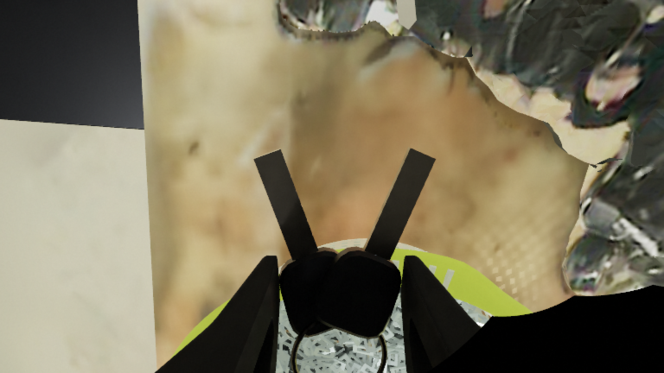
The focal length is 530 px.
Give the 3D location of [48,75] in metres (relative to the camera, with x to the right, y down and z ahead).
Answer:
(-0.445, -0.174, 0.827)

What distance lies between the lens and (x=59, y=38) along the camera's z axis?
808 millimetres

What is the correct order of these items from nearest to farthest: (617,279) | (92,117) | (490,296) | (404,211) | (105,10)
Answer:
(404,211) < (490,296) < (617,279) < (105,10) < (92,117)

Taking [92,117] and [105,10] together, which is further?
[92,117]

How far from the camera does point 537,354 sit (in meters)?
0.016

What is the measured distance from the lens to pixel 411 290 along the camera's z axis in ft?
0.379

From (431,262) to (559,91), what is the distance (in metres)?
0.092

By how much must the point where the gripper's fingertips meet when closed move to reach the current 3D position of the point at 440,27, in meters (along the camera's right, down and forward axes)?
(0.041, -0.085, 0.078)

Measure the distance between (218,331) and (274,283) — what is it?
0.030 metres

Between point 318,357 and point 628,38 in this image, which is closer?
point 628,38

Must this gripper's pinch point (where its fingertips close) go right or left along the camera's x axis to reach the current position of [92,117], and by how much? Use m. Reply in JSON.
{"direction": "left", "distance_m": 0.388}

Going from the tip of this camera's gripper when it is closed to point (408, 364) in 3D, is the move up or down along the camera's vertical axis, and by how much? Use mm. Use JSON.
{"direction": "down", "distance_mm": 19}

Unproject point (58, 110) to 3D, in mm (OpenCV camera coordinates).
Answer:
(-439, -121, 846)

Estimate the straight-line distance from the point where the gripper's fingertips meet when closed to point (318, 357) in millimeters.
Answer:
137

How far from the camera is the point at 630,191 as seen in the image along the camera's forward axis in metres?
0.218

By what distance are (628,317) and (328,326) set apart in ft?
0.384

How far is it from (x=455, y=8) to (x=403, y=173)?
0.356 feet

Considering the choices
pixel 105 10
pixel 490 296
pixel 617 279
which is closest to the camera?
pixel 490 296

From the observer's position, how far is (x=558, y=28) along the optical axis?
19.0 cm

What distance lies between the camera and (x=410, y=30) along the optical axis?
0.209 m

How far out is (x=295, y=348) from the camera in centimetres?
12.7

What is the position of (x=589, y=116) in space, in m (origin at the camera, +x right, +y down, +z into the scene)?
(0.102, -0.028, 0.209)

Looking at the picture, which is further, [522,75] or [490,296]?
[522,75]

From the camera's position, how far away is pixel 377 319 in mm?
124

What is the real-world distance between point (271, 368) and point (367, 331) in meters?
0.024

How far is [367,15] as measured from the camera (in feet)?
0.677

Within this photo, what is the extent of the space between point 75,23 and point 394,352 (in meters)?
0.766
